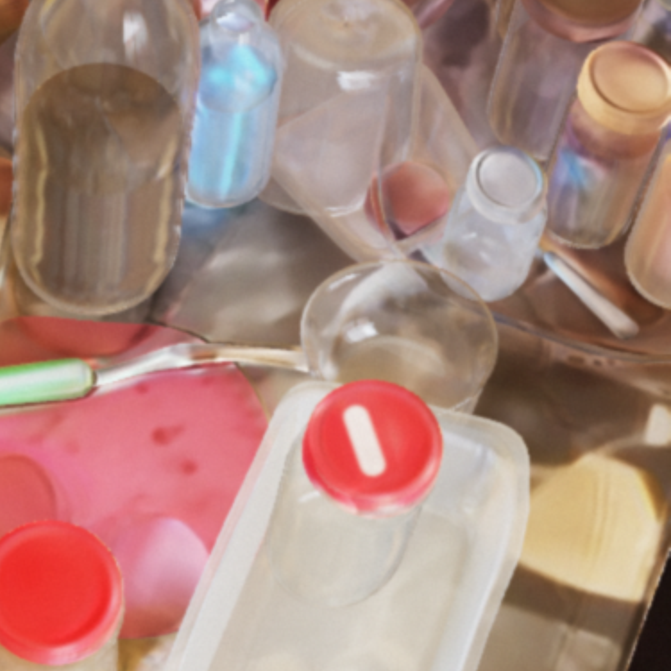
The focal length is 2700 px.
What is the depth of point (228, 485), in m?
1.233
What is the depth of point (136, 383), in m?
1.258
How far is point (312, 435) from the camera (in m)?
1.120
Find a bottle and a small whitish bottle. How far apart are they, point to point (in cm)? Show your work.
Bottle: pixel (81, 122), depth ≈ 113.1 cm
Small whitish bottle: pixel (503, 254), depth ≈ 124.2 cm
Offset in the image plane ≈ 20.5 cm
Depth offset = 124.2 - 113.1 = 11.1 cm
Distance = √(offset in the image plane² + depth offset²) = √(20.5² + 11.1²) = 23.3 cm
